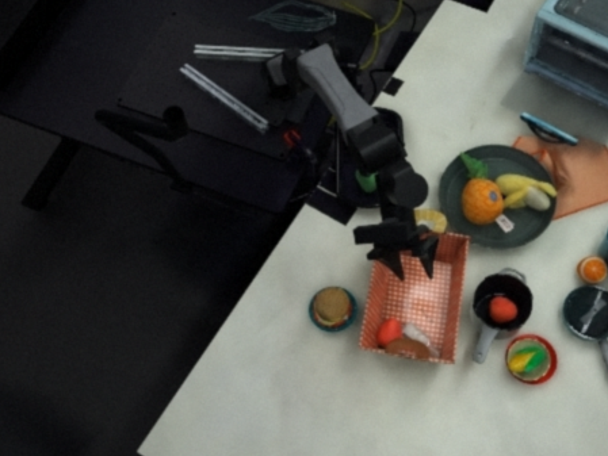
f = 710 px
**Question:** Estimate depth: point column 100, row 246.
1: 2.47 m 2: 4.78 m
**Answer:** 1

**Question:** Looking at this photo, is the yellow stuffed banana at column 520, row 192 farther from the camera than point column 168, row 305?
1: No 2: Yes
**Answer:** 1

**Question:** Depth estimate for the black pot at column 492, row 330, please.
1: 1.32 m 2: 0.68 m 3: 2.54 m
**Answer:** 1

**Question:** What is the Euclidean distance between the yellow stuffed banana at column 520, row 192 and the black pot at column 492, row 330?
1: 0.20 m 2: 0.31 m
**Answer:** 2

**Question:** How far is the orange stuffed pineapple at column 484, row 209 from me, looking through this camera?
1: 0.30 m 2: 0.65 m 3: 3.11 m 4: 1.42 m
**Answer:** 4

